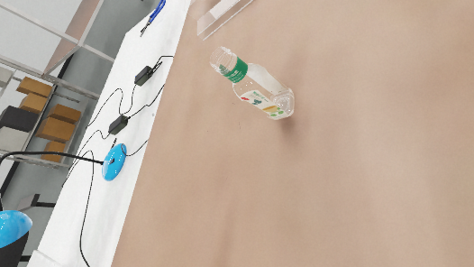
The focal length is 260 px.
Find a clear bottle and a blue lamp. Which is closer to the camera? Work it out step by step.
Clear bottle: pixel (263, 85), depth ≈ 46.3 cm
Blue lamp: pixel (14, 225), depth ≈ 73.9 cm
Depths: 46.3 < 73.9
Closer to the camera: clear bottle
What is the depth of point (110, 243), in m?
0.789
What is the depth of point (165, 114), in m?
0.875
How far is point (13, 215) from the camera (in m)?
0.754
